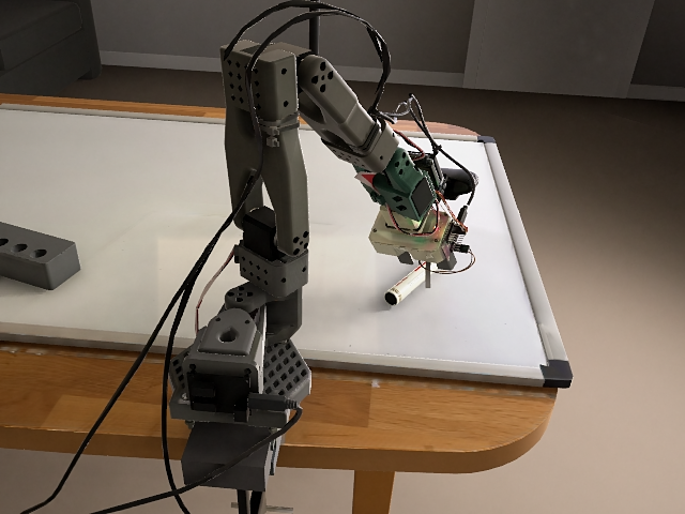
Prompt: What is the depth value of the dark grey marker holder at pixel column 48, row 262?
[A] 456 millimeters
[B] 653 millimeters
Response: [B]

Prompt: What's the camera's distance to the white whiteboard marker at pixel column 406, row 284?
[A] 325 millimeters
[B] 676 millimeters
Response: [B]

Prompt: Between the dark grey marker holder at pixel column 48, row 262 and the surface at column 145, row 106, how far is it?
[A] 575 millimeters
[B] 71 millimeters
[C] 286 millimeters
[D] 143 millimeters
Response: [A]

